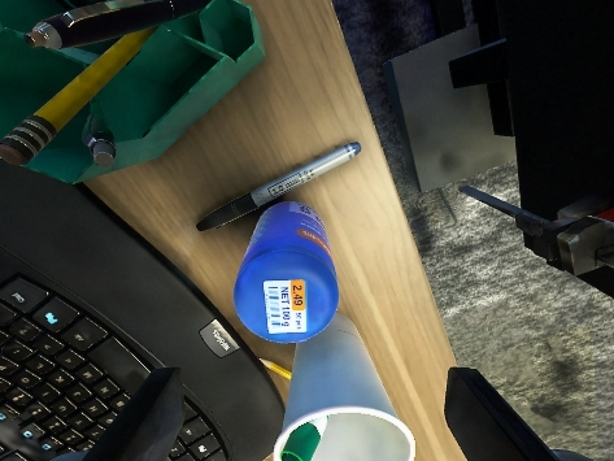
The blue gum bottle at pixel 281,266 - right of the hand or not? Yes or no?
No
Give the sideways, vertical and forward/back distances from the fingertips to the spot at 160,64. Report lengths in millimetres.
82 mm left, 127 mm up and 80 mm forward.
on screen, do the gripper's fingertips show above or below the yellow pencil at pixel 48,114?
In the image, the gripper's fingertips are below the yellow pencil at pixel 48,114.
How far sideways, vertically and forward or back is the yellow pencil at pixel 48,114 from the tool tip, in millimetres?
Shift 87 mm left, 87 mm up and 7 mm forward.
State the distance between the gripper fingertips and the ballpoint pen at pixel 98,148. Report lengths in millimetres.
Around 111 mm, I'd say.
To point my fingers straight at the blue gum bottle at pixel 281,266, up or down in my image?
Up.
